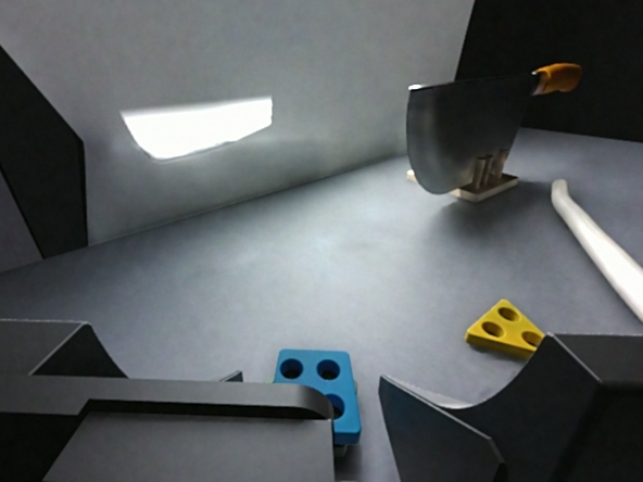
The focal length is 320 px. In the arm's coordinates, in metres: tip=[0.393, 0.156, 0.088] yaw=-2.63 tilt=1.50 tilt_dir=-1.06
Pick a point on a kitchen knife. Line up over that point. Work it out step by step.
Kitchen knife: at (453, 143)
Going straight down, the gripper lands at: (310, 392)
Offset right in the picture ≈ 0.150 m
Offset up in the picture ≈ 0.245 m
Picture right, in the arm's axes = (cos(yaw), sin(yaw)) = (cos(-2.63), sin(-2.63)) = (-0.872, -0.490)
Picture up, in the arm's axes = (-sin(yaw), cos(yaw)) = (0.490, -0.872)
Move = offset right × picture right + offset up × picture up = 0.150 × (-0.872, -0.490) + 0.245 × (0.490, -0.872) = (-0.011, -0.287) m
Target = tip + move = (0.393, 0.156) + (-0.011, -0.287) = (0.382, -0.131) m
Length of the move = √((-0.011)² + (-0.287)²) = 0.287 m
Lined up before moving (within 0.02 m)? 0.287 ≥ 0.02, so no
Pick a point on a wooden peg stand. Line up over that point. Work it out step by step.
Wooden peg stand: at (493, 180)
Going straight down, the gripper lands at: (310, 392)
Offset right in the picture ≈ 0.244 m
Offset up in the picture ≈ 0.316 m
Picture right, in the arm's axes = (cos(yaw), sin(yaw)) = (cos(-2.63), sin(-2.63)) = (-0.872, -0.490)
Picture up, in the arm's axes = (-sin(yaw), cos(yaw)) = (0.490, -0.872)
Move = offset right × picture right + offset up × picture up = 0.244 × (-0.872, -0.490) + 0.316 × (0.490, -0.872) = (-0.058, -0.395) m
Target = tip + move = (0.393, 0.156) + (-0.058, -0.395) = (0.335, -0.239) m
Length of the move = √((-0.058)² + (-0.395)²) = 0.399 m
Lined up before moving (within 0.02 m)? 0.399 ≥ 0.02, so no
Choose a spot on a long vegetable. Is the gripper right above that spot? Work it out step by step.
Long vegetable: at (595, 239)
Going straight down, the gripper lands at: (310, 392)
Offset right in the picture ≈ 0.245 m
Offset up in the picture ≈ 0.149 m
Picture right, in the arm's axes = (cos(yaw), sin(yaw)) = (cos(-2.63), sin(-2.63)) = (-0.872, -0.490)
Picture up, in the arm's axes = (-sin(yaw), cos(yaw)) = (0.490, -0.872)
Move = offset right × picture right + offset up × picture up = 0.245 × (-0.872, -0.490) + 0.149 × (0.490, -0.872) = (-0.141, -0.250) m
Target = tip + move = (0.393, 0.156) + (-0.141, -0.250) = (0.252, -0.094) m
Length of the move = √((-0.141)² + (-0.250)²) = 0.287 m
Lined up (within 0.02 m)? 0.287 ≥ 0.02, so no
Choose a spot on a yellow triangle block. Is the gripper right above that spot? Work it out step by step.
Yellow triangle block: at (496, 325)
Going straight down, the gripper lands at: (310, 392)
Offset right in the picture ≈ 0.119 m
Offset up in the picture ≈ 0.057 m
Picture right, in the arm's axes = (cos(yaw), sin(yaw)) = (cos(-2.63), sin(-2.63)) = (-0.872, -0.490)
Picture up, in the arm's axes = (-sin(yaw), cos(yaw)) = (0.490, -0.872)
Move = offset right × picture right + offset up × picture up = 0.119 × (-0.872, -0.490) + 0.057 × (0.490, -0.872) = (-0.076, -0.108) m
Target = tip + move = (0.393, 0.156) + (-0.076, -0.108) = (0.317, 0.048) m
Length of the move = √((-0.076)² + (-0.108)²) = 0.132 m
Lined up (within 0.02 m)? 0.132 ≥ 0.02, so no
